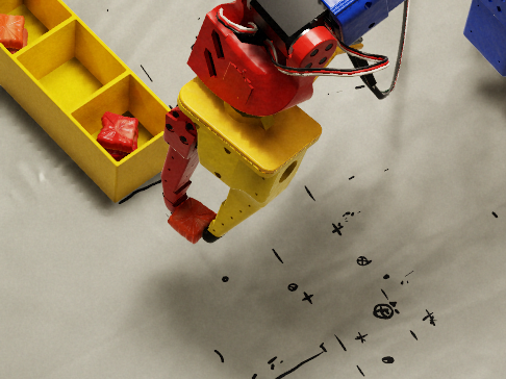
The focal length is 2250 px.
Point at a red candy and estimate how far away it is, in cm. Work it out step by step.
Position in the image: (114, 139)
Edge pixels: (113, 149), (121, 115)
Span in pixels = √((121 - 113)² + (149 - 115)²) = 35 px
True span ≈ 2.1 cm
Distance = focal length × true span / span in pixels = 2250 × 2.1 / 35 = 135.0 cm
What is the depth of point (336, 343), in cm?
126.4
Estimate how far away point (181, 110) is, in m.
1.151
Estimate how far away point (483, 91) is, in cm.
136.1
